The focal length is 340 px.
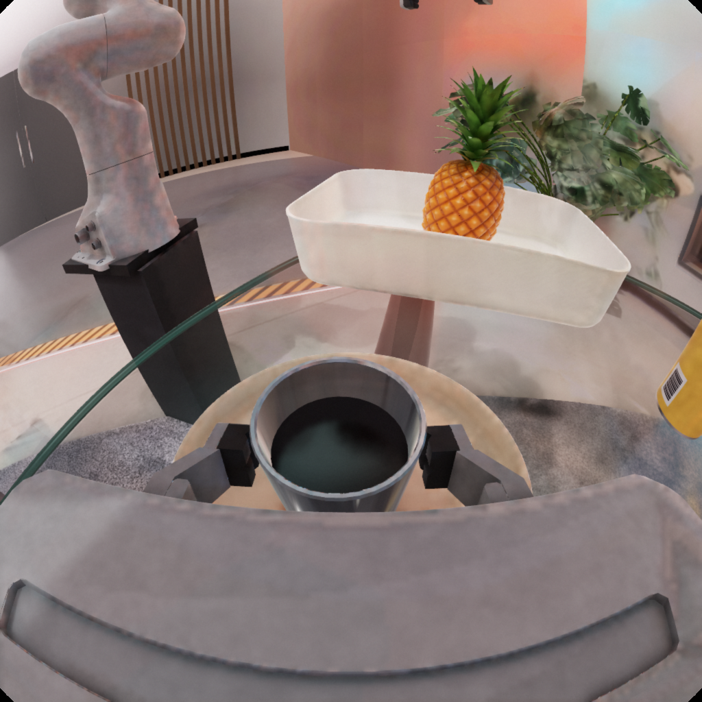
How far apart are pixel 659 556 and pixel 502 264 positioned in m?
0.255

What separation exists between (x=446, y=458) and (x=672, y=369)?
26.4 cm

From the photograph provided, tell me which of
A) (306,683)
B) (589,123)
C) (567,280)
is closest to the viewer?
(306,683)

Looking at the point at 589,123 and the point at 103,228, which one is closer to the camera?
the point at 103,228

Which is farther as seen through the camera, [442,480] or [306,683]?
[442,480]

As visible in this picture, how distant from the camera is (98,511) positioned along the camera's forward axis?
60mm

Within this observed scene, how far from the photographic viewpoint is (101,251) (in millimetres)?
402

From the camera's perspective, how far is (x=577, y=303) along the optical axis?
0.262 meters

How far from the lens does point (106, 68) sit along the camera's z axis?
9.71 inches

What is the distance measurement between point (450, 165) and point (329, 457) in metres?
0.319

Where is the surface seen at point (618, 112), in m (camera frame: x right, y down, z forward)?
(0.874, -0.782, 0.646)

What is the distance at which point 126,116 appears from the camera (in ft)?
0.979

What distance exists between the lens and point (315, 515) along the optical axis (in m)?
0.069

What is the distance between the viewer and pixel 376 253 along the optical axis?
0.290 m

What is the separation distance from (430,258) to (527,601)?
0.879ft

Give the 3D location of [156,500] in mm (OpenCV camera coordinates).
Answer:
(-49, 37, 69)

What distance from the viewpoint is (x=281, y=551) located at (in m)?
0.059
